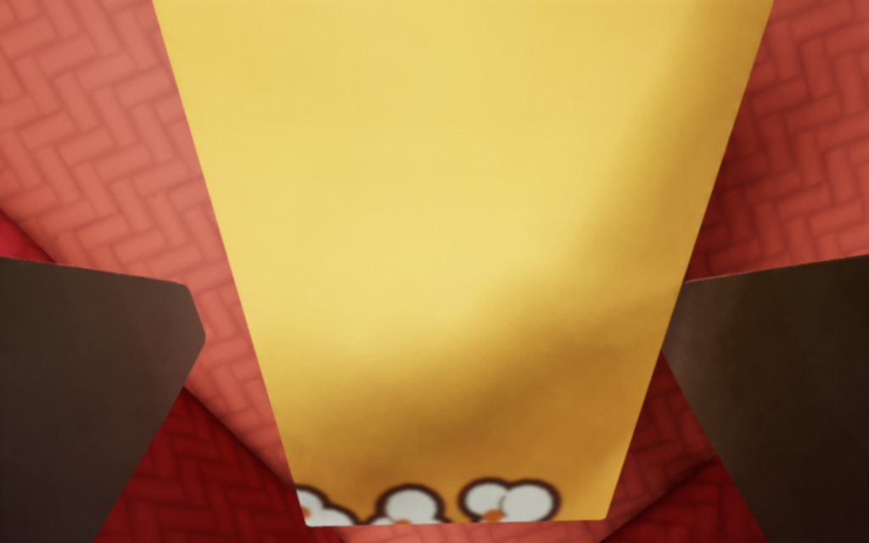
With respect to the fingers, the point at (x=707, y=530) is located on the right.
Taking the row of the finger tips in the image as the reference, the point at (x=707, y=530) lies below it.
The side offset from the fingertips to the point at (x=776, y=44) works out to 8.6 cm right.
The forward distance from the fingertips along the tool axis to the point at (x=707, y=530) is 0.7 cm.
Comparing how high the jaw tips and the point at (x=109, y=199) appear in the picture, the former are lower.
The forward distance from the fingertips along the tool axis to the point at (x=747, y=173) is 6.2 cm.
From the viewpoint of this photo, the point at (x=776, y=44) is 12.7 cm away.
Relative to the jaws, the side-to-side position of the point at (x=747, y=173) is 8.3 cm right.
